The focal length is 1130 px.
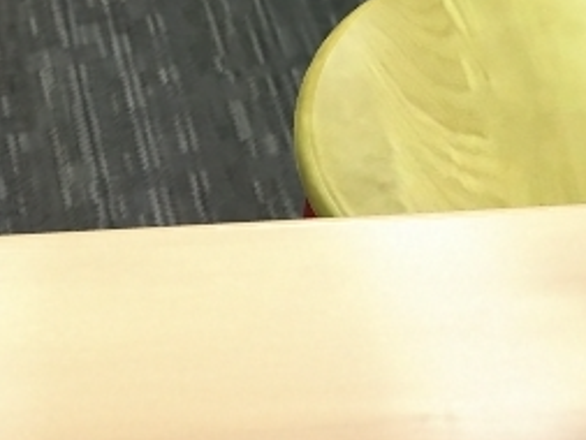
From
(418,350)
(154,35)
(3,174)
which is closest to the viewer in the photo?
(418,350)

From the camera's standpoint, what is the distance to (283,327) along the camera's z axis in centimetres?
38.0

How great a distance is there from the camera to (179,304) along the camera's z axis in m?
0.38

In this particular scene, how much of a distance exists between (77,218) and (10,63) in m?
0.32

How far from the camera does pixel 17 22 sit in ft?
5.82

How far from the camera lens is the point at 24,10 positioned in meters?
1.79

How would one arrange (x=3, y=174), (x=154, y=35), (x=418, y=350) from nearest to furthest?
(x=418, y=350) → (x=3, y=174) → (x=154, y=35)

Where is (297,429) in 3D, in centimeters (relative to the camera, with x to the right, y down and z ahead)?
(0.1, 6.7, 36.0)

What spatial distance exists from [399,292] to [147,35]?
1.44 meters

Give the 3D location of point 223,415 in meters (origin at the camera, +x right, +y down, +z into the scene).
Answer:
(-0.022, 0.063, 0.362)

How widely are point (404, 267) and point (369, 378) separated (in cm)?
4.4

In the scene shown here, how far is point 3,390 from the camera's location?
0.36m

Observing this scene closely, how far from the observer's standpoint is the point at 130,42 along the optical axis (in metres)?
1.76

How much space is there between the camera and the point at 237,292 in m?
0.39

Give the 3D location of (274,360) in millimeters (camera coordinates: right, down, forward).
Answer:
(-6, 46, 373)

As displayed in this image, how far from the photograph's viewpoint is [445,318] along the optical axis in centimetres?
38.4

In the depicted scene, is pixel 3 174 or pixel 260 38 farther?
pixel 260 38

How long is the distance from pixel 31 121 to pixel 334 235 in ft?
4.39

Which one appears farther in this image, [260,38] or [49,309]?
[260,38]

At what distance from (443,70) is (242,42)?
94.5 centimetres

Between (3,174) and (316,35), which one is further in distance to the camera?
(316,35)

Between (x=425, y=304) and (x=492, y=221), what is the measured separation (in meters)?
0.04

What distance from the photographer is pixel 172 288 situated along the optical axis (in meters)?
0.39
